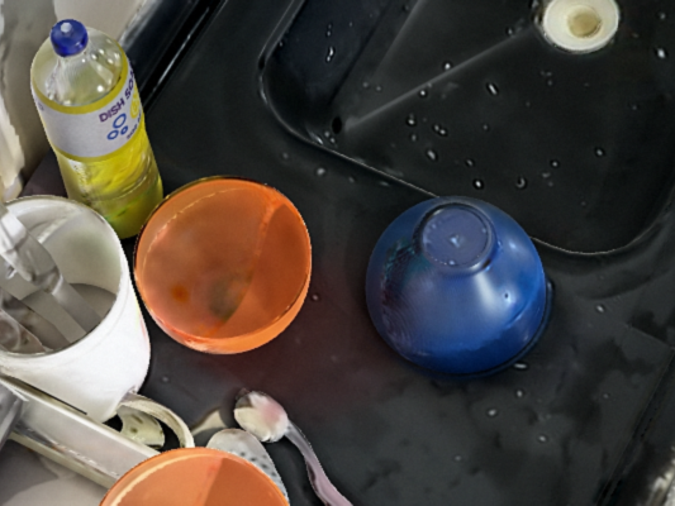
The estimated depth of the orange bowl @ (229, 261) from the camera is 1.48m.
The estimated depth of the silver grey spatula @ (32, 270) from the camera is 1.38m.
The pink utensil @ (267, 426) has a depth from the camera of 1.41m.
